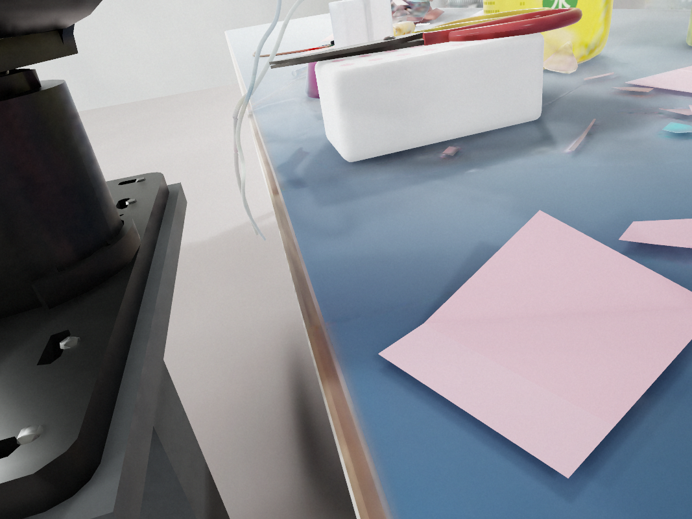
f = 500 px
Which lies at a shorter distance from the camera: the small pink paper square at (594, 344) or the white cable at (238, 138)?
small pink paper square
What's the camera depth reading for the scissors at (517, 26) (cm)? Number only.
28.7
Distance of the surface at (210, 392) from the lens (cm)? Number only.
124.9
If I'm looking through this camera, how far away is the surface at (432, 375) (cm)? Number only.
12.5
Which one is more distant from the lens: the surface at (85, 395) or the surface at (215, 344)?
surface at (215, 344)
Looking at this photo, what's the depth of the surface at (38, 510) (cm)? Number only.
10.1
